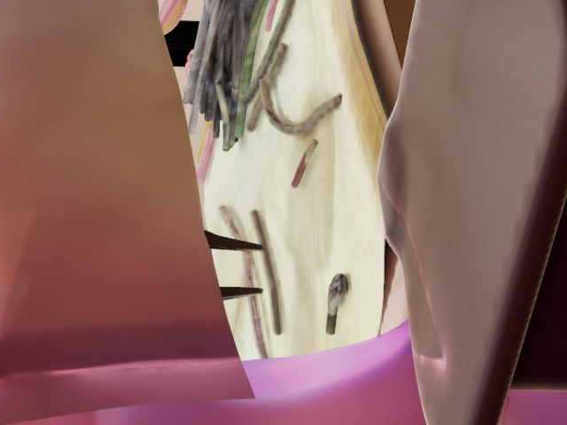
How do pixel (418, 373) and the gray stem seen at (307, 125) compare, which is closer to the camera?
pixel (418, 373)

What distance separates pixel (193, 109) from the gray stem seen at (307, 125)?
0.30 m

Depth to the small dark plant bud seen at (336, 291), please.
1.80 m

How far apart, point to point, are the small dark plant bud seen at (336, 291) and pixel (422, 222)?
0.29 m

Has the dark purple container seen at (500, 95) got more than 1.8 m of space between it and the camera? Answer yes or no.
no

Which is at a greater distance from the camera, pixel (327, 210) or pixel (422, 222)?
pixel (327, 210)

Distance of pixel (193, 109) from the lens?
2.21 m

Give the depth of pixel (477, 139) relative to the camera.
1.40 m

